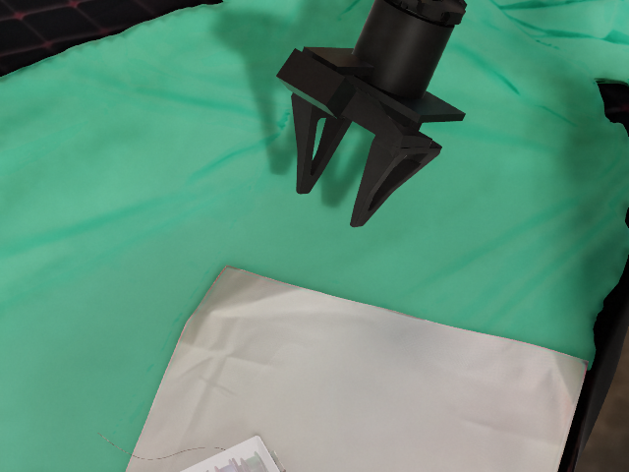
Query: Along the viewing direction, how far away is the spot at (202, 145)?
Result: 1.32 m
Query: Any idea how far the spot at (147, 462) is from the spot at (144, 187)?
Result: 0.25 m
Query: How far back from the lens is the spot at (147, 462)?
Result: 1.15 m
Query: Quick one: depth of the spot at (328, 359)?
Result: 1.19 m
Query: Does the spot at (166, 214) lie beyond 1 m of the camera? True or false?
Result: True
Query: Work out how far the spot at (505, 376) is from the camera's viewpoint.
Result: 1.17 m
Query: Let me know the depth of the spot at (143, 157).
Result: 1.31 m
